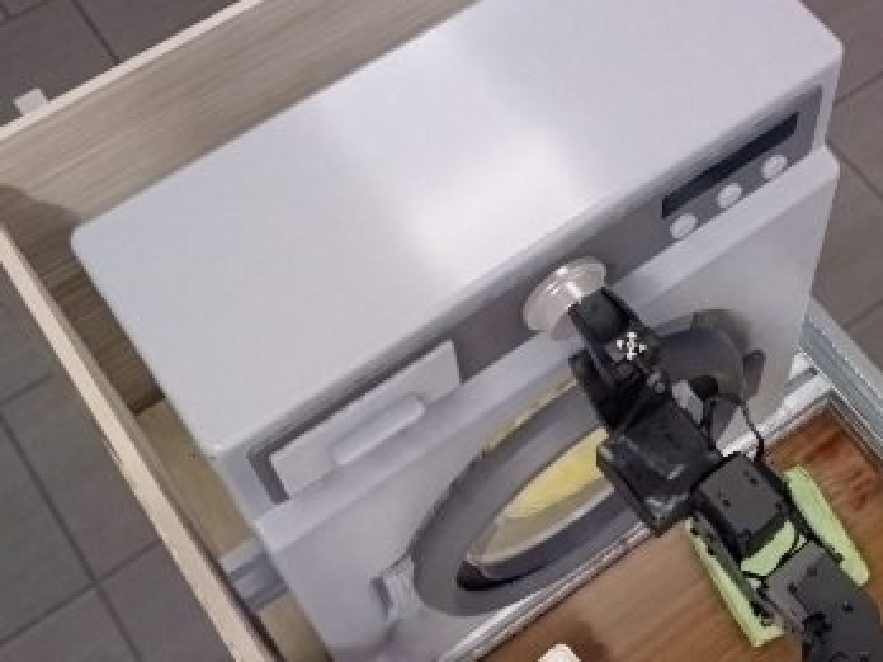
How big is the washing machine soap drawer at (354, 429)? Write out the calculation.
Actual span ≈ 10.1 cm
Edges: (279, 479), (456, 364)
Span in pixels = √((456 − 279)² + (479 − 364)²) = 211 px
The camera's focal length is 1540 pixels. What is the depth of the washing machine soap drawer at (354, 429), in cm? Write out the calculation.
Depth = focal length × actual span / span in pixels = 1540 × 10.1 / 211 = 73.7 cm
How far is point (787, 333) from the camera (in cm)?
105.6
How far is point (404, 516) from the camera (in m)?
0.846
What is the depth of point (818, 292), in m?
2.255
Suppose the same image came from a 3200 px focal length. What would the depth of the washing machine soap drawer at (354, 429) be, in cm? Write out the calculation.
Depth = focal length × actual span / span in pixels = 3200 × 10.1 / 211 = 153.2 cm
